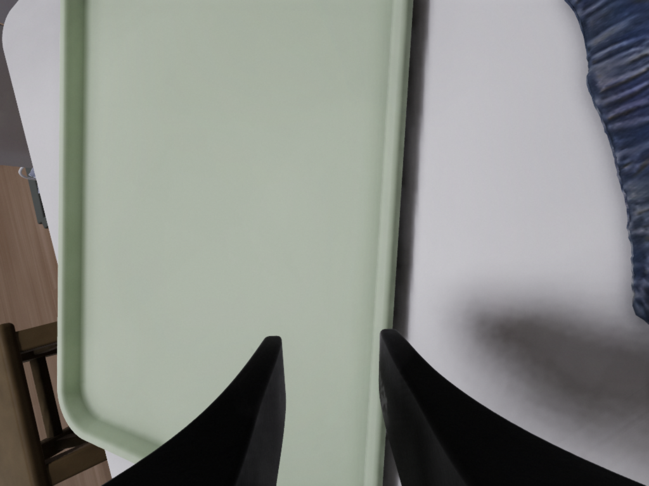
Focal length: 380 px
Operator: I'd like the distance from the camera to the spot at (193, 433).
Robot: approx. 64 millimeters
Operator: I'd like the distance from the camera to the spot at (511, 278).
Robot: approx. 171 millimeters
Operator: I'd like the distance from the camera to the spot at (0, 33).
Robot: approx. 397 millimeters
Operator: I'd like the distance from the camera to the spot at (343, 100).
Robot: approx. 200 millimeters
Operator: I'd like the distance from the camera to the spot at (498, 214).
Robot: approx. 172 millimeters
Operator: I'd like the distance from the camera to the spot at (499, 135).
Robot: approx. 171 millimeters
